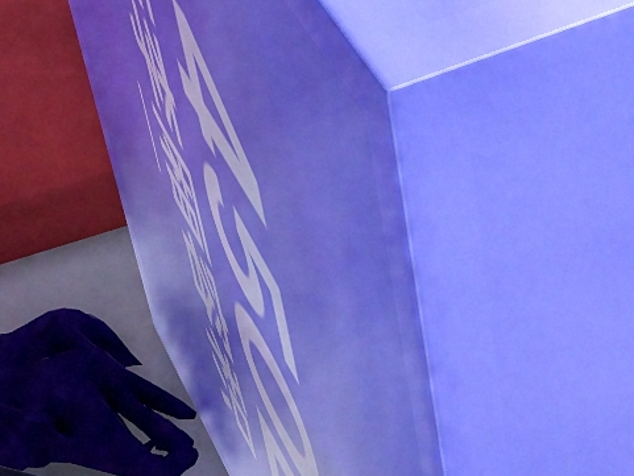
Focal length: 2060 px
I need to know: is the spot at pixel (414, 369) over 370 millimetres from the camera?
Answer: Yes.
From the camera's viewpoint, is the spot at pixel (355, 71) closer in than the spot at pixel (19, 423)?
Answer: Yes.
If you measured straight from the spot at pixel (207, 274) to the dark purple cloth at (34, 372) with a ruler, what would you get? [millimetres]
Answer: 249 millimetres.
Quick one: depth of the dark purple cloth at (34, 372)? [millimetres]
Answer: 1120 millimetres.
Measure the straight-line distance from the spot at pixel (595, 322) to the spot at pixel (414, 369). [millimetres]
Answer: 52 millimetres.
